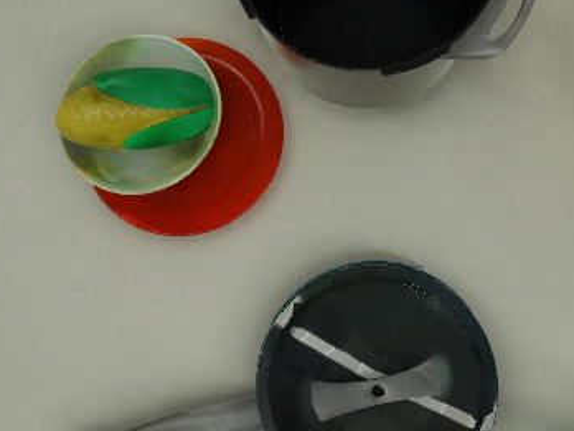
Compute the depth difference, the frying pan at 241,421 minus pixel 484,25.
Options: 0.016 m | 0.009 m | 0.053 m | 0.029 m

0.053 m

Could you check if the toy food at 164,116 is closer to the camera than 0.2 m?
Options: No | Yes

No

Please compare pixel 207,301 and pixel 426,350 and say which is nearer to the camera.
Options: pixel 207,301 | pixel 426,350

pixel 426,350

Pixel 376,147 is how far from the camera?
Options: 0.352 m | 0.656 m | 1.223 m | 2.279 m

0.352 m

